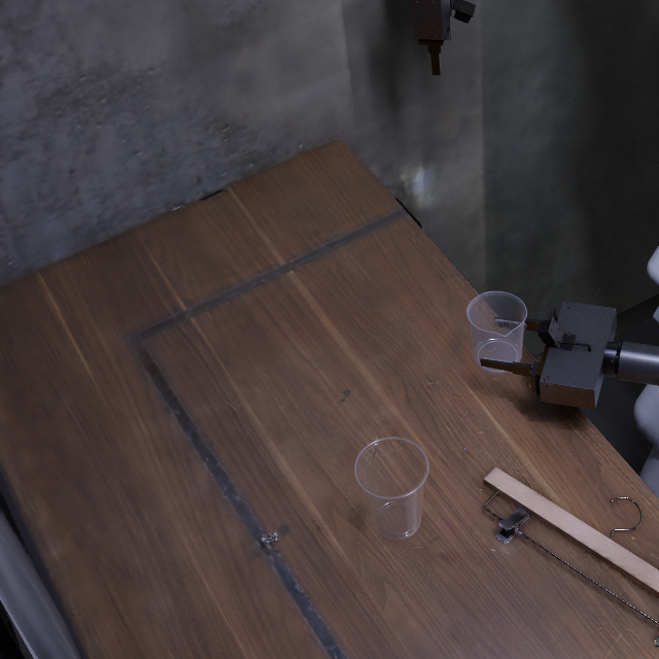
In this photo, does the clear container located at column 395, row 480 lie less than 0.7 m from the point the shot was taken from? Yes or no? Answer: No
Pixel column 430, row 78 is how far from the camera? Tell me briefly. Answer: Depth: 2.23 m.
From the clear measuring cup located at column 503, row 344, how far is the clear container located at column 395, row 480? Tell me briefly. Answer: It comes to 0.23 m.
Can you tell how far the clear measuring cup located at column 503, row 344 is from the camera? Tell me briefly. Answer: The depth is 1.74 m.
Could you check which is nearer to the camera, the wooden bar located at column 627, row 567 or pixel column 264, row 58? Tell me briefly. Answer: Closer: the wooden bar located at column 627, row 567
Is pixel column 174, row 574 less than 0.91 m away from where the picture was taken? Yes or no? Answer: No
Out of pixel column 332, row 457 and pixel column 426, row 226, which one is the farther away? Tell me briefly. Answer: That would be pixel column 426, row 226.
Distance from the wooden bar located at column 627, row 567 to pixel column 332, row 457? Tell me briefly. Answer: The distance is about 0.42 m.
